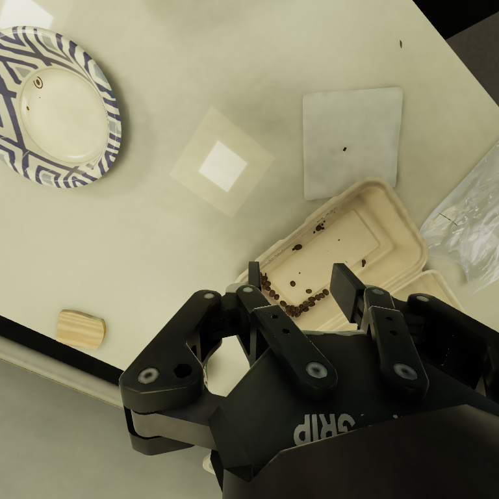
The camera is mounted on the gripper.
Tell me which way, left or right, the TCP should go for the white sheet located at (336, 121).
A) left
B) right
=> B
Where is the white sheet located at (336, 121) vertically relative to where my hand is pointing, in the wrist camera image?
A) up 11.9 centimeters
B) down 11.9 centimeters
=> A
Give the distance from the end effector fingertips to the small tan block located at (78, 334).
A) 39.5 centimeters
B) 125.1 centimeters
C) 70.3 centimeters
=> A
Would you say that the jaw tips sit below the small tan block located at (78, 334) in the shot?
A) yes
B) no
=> B
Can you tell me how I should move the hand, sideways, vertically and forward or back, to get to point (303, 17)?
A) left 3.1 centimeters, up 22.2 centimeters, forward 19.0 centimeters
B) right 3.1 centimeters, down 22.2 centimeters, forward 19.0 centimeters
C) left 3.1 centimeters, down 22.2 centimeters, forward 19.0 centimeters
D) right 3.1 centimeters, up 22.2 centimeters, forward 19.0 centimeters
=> D
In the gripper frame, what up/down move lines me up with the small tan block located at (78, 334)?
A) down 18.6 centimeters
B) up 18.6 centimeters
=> A
